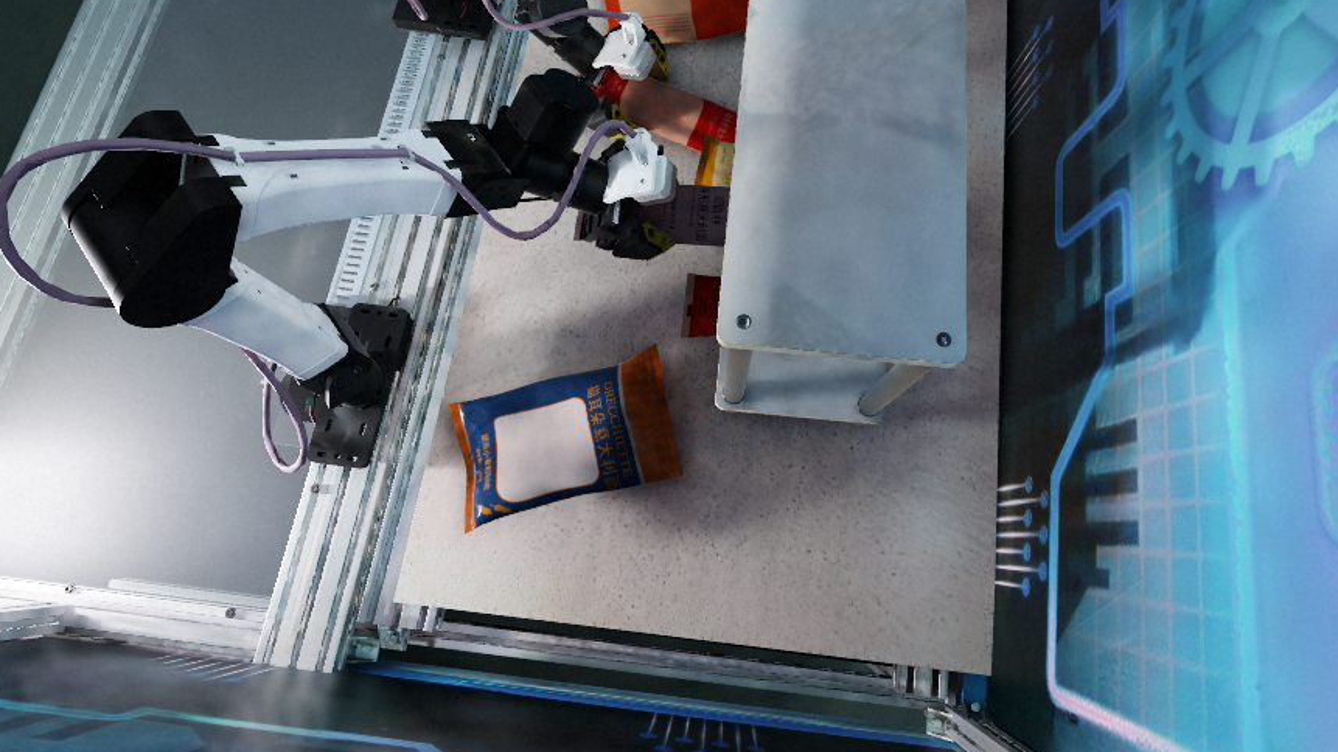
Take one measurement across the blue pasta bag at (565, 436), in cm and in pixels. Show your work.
Actual span ≈ 24.5 cm
Edges: (464, 464), (668, 409)
Span in the image = √((668 - 464)² + (464 - 409)²) = 211 px
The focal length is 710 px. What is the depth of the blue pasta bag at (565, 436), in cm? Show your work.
Distance from the camera = focal length × actual span / span in the image = 710 × 24.5 / 211 = 82.4 cm
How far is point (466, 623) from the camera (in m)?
0.87
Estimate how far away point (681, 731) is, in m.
0.75
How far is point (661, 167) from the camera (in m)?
0.72
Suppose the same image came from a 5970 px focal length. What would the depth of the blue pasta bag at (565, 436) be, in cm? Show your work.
Distance from the camera = focal length × actual span / span in the image = 5970 × 24.5 / 211 = 693.2 cm
